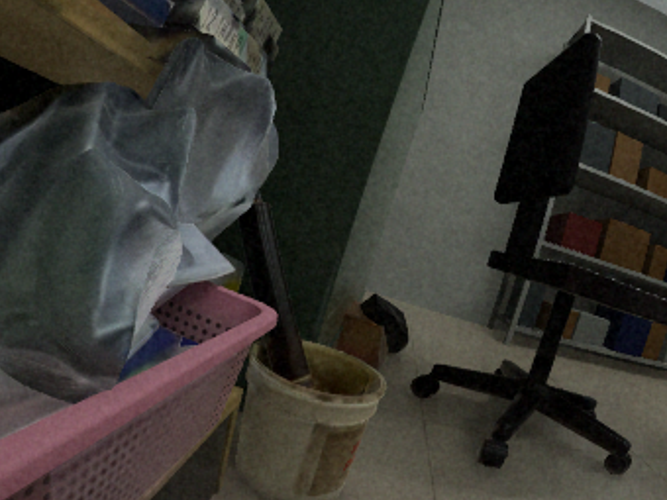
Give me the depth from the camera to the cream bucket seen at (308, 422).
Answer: 44 centimeters
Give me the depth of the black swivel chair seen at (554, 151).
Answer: 63 centimeters
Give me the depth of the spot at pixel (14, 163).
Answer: 18 centimeters
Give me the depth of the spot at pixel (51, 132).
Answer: 19 centimeters
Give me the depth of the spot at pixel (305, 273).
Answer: 65 centimeters
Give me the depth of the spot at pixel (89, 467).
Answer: 14 centimeters
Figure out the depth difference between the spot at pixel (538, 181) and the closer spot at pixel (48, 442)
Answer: 58 centimeters
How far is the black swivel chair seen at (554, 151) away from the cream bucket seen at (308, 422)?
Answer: 59 centimeters
